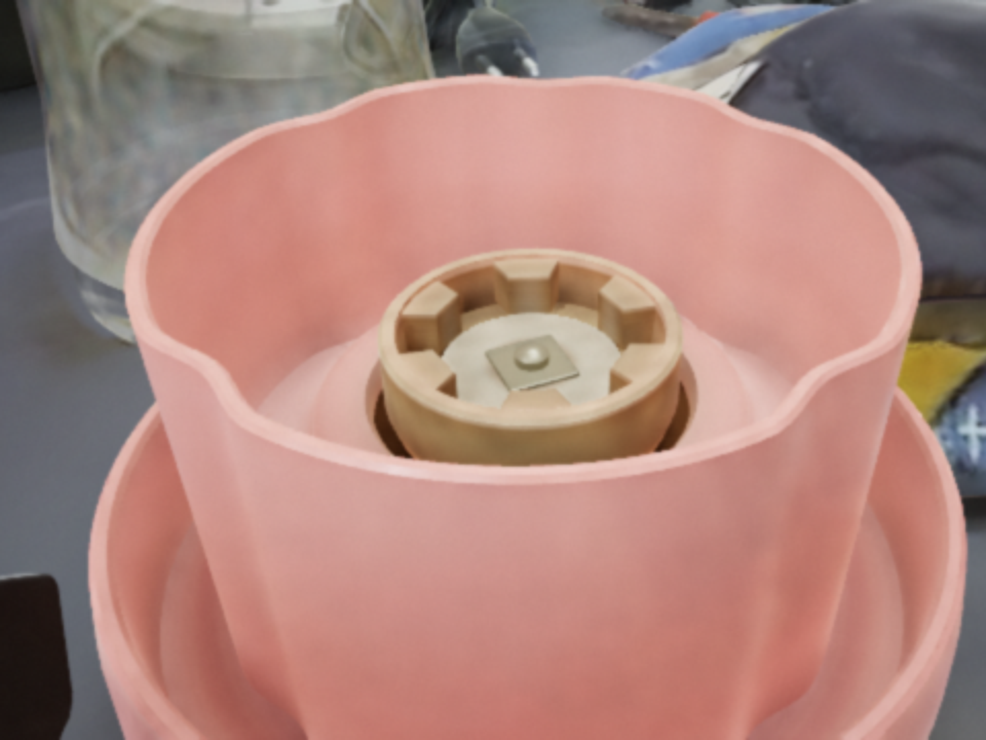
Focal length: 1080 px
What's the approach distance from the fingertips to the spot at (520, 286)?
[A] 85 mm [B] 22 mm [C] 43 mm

C

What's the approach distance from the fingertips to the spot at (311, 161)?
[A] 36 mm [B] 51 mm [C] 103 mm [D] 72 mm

B

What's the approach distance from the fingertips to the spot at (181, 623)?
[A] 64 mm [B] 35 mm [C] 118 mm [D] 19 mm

B

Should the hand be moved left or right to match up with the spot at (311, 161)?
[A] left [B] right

A

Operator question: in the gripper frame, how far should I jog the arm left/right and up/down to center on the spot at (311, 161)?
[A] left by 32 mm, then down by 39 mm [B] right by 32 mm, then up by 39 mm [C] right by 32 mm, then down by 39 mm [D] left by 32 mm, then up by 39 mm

D

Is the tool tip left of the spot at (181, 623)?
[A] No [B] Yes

A

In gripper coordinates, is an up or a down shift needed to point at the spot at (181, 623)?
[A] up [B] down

B

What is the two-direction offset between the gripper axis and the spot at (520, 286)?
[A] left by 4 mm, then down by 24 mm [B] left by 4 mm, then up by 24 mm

B

